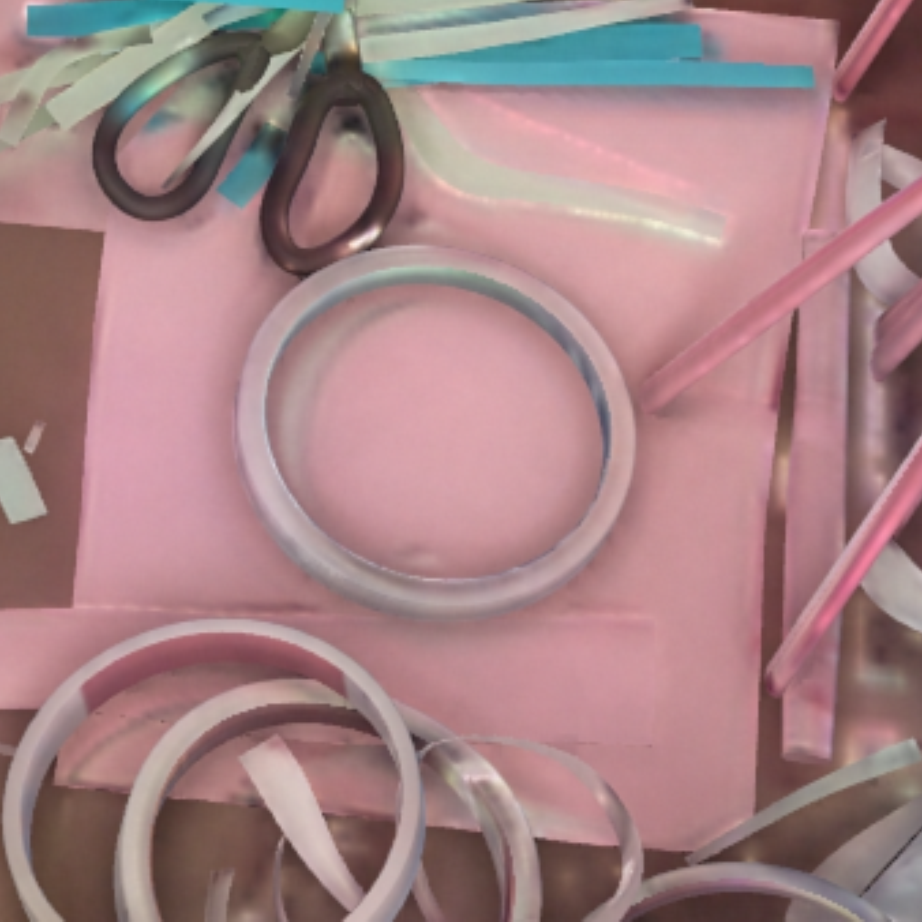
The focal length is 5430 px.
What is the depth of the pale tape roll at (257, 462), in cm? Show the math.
Actual size ≈ 8.9 cm
Edges: (231, 433), (634, 433)
Size in the image = 634 - 231 = 403 px
Distance from the camera = focal length * actual size / size in the image = 5430 * 8.9 / 403 = 119.9 cm
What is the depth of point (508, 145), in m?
1.233
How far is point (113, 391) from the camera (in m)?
1.192
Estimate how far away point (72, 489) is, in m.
1.182
